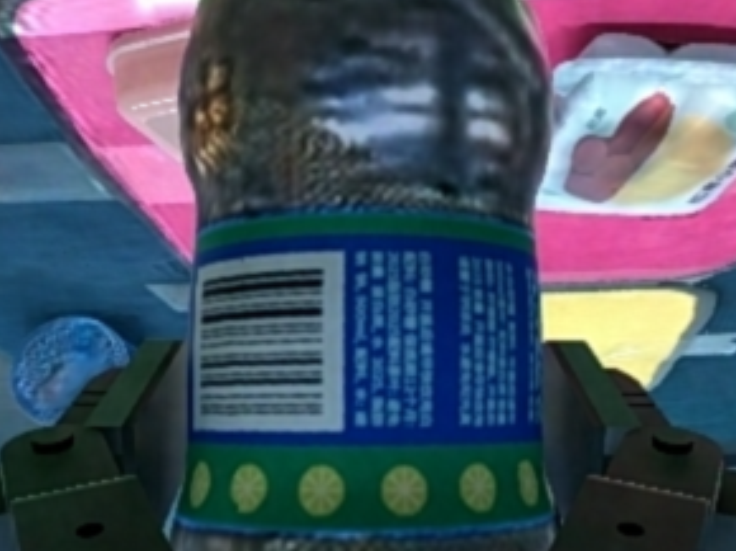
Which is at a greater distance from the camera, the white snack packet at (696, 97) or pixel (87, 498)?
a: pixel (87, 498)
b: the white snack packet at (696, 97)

b

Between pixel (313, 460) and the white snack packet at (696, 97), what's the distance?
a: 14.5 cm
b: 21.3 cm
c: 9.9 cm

b

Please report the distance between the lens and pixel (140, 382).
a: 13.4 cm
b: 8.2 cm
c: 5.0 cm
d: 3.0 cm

a

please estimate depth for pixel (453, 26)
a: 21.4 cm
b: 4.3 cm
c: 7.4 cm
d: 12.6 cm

d

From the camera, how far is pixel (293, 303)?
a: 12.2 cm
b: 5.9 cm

a

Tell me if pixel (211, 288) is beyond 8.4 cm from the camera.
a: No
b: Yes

b

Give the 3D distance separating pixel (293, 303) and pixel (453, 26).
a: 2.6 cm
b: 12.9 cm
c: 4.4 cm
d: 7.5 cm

c

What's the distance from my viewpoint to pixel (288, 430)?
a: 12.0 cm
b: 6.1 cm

a

